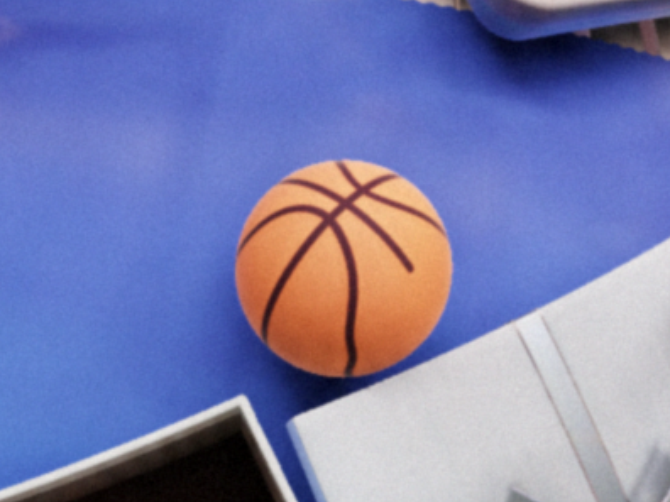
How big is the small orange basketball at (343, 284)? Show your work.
Actual size: about 5.6 cm
Endpoints: (343, 160), (343, 376)
Size in pixels = 376 - 160 = 216 px
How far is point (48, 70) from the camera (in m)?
0.240
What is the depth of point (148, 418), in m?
0.185
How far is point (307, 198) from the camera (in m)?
0.155
